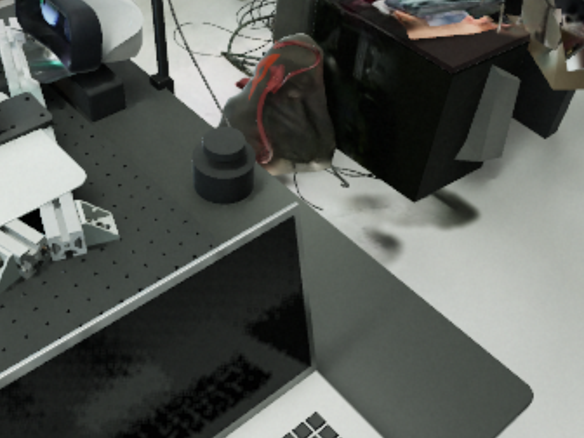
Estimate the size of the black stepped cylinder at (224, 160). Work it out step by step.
Real span: about 9.7 cm
Opposite edges: (224, 126), (224, 205)
Apparent span = 205 - 126 = 79 px
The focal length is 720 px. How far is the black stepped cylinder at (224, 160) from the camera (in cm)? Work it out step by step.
Distance from the camera = focal length * real span / apparent span = 720 * 9.7 / 79 = 88.4 cm
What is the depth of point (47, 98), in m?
1.021
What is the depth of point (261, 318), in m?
0.648
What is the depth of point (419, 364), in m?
0.770
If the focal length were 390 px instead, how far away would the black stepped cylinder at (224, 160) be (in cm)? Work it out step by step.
Distance from the camera = focal length * real span / apparent span = 390 * 9.7 / 79 = 47.9 cm
